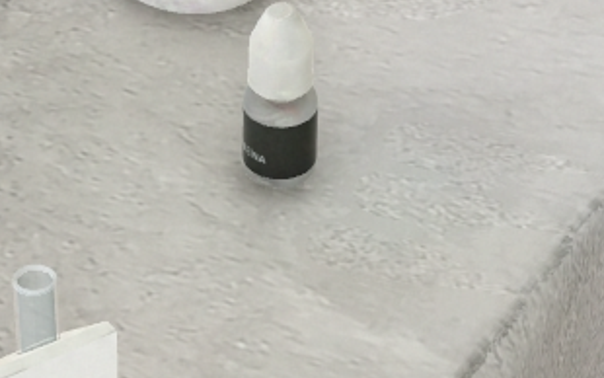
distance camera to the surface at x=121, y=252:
1.37 m
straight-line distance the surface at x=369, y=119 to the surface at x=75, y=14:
0.10 m
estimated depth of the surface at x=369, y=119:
1.41 m
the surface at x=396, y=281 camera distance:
1.36 m
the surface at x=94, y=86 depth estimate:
1.42 m
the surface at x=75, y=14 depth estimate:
1.45 m
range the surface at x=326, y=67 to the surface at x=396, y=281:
0.10 m
